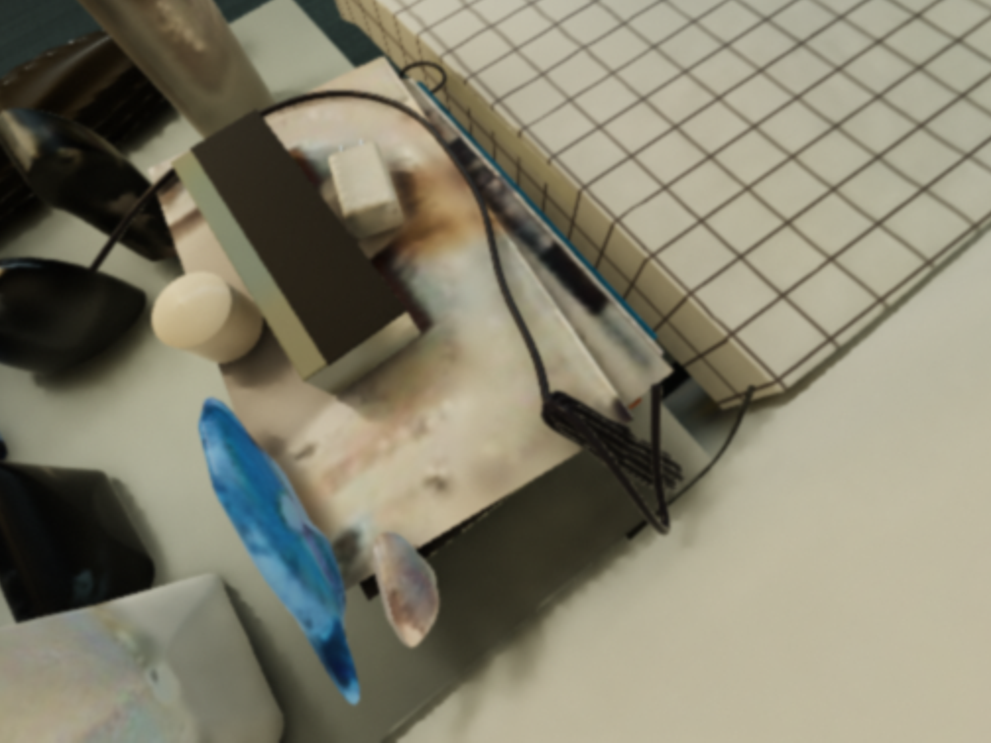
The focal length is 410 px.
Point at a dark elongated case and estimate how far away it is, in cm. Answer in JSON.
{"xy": [30, 134], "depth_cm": 23.8}
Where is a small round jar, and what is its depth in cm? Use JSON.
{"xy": [195, 299], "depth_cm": 20.4}
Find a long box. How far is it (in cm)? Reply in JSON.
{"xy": [327, 317], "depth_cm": 19.8}
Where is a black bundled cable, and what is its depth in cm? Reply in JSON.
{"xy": [643, 468], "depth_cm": 21.0}
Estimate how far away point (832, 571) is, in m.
0.116
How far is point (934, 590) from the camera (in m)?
0.089
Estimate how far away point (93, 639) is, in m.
0.171
